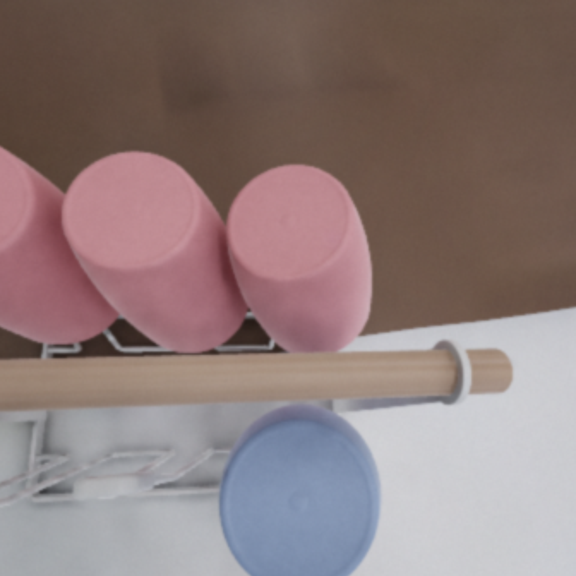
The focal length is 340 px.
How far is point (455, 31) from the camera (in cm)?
38.0
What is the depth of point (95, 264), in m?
0.127
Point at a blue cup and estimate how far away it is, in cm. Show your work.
Position in the image: (300, 506)
Edge pixels: (219, 499), (382, 499)
Apparent size = 382 - 219 = 163 px
Real size ≈ 5.4 cm
Depth = focal length · real size / apparent size = 340 · 5.4 / 163 = 11.3 cm
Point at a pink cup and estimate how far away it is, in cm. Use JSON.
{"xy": [30, 278], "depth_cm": 14.1}
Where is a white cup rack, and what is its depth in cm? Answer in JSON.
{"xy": [450, 374], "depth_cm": 10.3}
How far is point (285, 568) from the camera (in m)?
0.107
